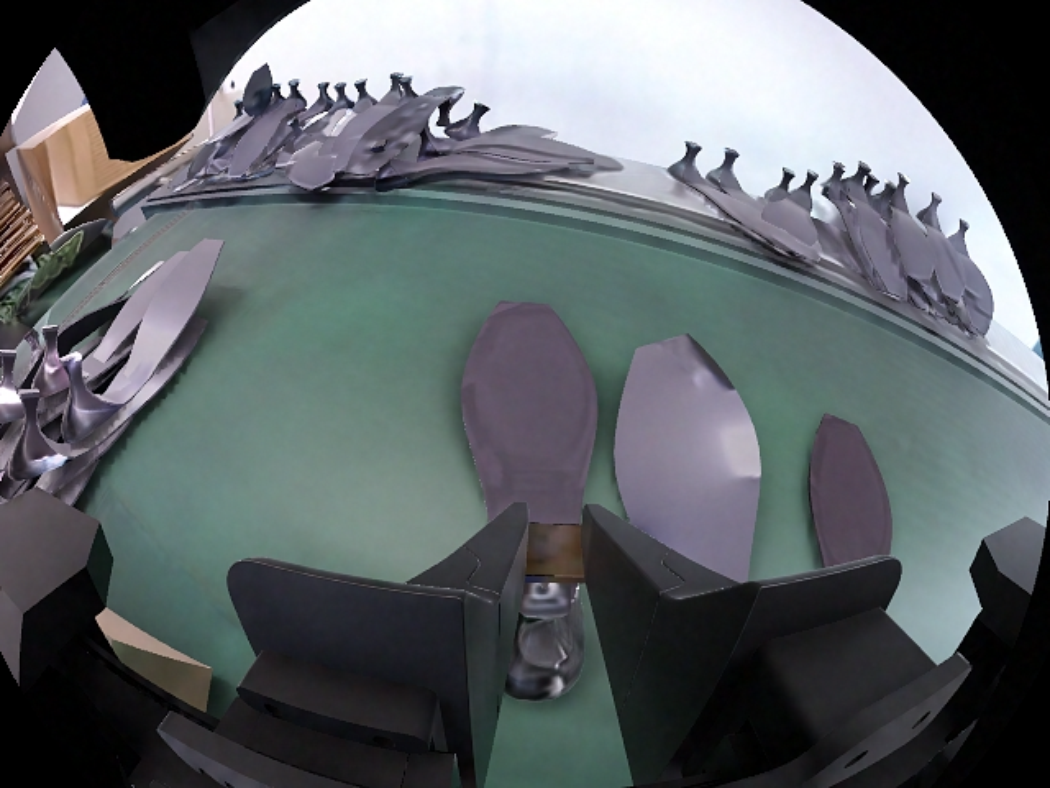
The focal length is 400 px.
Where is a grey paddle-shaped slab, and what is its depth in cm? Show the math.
Location: (507, 401)
Endpoints: (462, 409), (597, 414)
Apparent size = √((597 - 462)² + (414 - 409)²) = 135 px
True size ≈ 7.6 cm
Distance = focal length · true size / apparent size = 400 · 7.6 / 135 = 22.5 cm
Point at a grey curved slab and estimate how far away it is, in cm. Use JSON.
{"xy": [87, 414], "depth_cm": 17.1}
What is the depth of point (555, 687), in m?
0.128
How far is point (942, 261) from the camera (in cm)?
32.4
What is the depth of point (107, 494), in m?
0.172
